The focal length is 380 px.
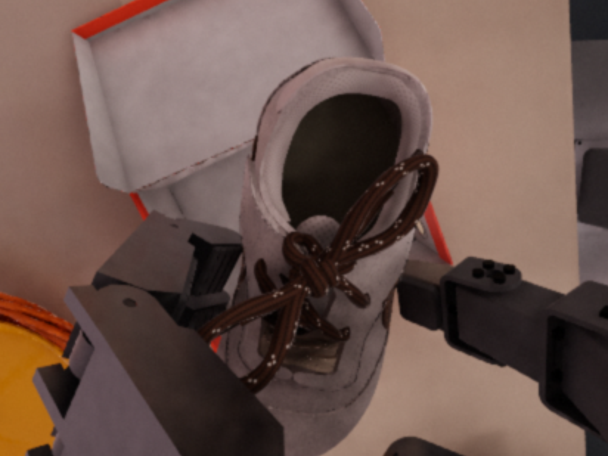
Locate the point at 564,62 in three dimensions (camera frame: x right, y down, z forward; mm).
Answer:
(249, -158, 369)

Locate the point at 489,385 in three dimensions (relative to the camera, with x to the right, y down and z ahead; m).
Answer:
(0.208, 0.178, 0.436)

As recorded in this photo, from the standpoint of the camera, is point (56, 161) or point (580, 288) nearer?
point (580, 288)

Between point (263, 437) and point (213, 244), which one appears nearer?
point (263, 437)

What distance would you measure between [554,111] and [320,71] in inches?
14.42

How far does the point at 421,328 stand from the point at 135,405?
0.394 m

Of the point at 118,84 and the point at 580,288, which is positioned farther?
the point at 118,84

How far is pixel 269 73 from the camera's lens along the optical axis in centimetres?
30.0

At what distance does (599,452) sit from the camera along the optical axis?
134.4cm

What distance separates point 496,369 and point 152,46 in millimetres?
476

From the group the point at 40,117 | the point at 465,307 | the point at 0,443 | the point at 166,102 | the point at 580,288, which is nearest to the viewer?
the point at 580,288

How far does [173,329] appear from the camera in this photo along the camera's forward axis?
0.081 meters

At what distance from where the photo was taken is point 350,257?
0.102m

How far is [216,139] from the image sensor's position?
29.0 cm

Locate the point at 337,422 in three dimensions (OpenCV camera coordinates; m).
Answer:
(0.014, 0.082, 0.163)

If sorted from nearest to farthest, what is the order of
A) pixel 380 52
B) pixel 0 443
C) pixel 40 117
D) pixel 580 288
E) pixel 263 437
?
pixel 263 437 → pixel 580 288 → pixel 380 52 → pixel 40 117 → pixel 0 443

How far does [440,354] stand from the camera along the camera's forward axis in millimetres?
425

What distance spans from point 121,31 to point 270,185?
0.305 meters

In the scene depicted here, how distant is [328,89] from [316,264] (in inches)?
2.05

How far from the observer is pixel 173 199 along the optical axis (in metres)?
0.369

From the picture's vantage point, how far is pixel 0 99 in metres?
0.347

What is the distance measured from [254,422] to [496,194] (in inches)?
15.29

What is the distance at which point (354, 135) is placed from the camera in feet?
0.529
